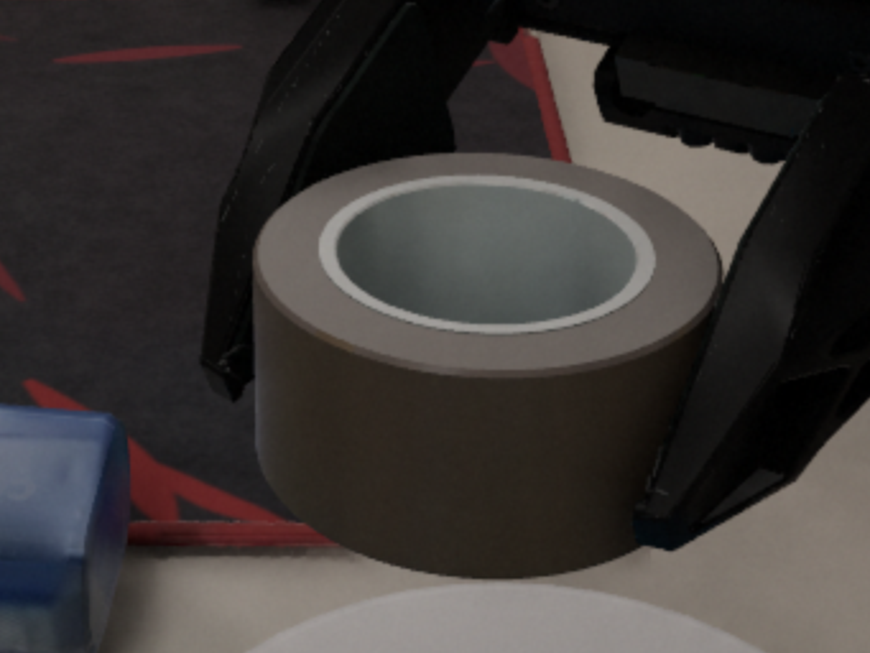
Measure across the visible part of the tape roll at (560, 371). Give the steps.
Real span ≈ 4.4 cm
Edge pixels: (255, 366), (690, 366)
Span in the image = 690 - 255 = 435 px
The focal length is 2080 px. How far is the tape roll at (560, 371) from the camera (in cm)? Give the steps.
Depth = focal length · real span / span in the image = 2080 · 4.4 / 435 = 21.0 cm
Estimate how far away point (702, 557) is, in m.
0.360
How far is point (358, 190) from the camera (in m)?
0.233
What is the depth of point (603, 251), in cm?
22.8
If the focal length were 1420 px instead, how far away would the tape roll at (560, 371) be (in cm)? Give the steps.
Depth = focal length · real span / span in the image = 1420 · 4.4 / 435 = 14.4 cm
